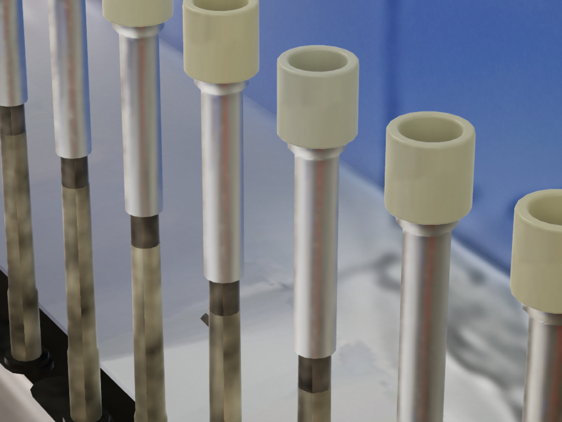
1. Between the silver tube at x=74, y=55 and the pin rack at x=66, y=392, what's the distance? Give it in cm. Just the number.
14.7
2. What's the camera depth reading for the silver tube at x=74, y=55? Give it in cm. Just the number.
65.9
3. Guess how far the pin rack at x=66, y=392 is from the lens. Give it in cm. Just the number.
74.5
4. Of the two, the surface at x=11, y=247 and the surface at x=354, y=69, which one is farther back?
surface at x=11, y=247
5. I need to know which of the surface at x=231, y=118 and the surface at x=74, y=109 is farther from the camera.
surface at x=74, y=109
